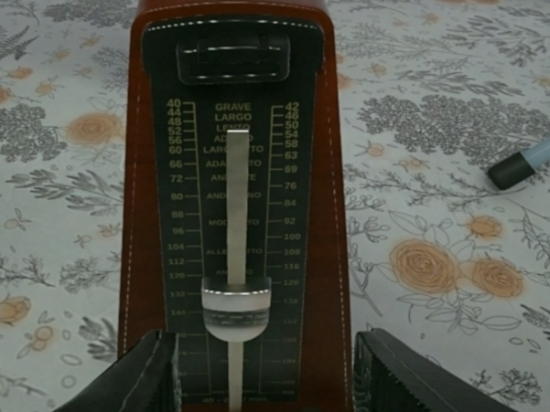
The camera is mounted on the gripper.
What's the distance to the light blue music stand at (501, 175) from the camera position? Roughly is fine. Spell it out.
thirty-four centimetres
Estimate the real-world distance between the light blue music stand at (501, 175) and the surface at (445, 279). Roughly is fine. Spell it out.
nine centimetres
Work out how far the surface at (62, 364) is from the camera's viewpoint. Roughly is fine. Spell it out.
twenty-four centimetres
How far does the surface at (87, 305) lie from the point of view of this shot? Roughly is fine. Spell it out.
twenty-seven centimetres
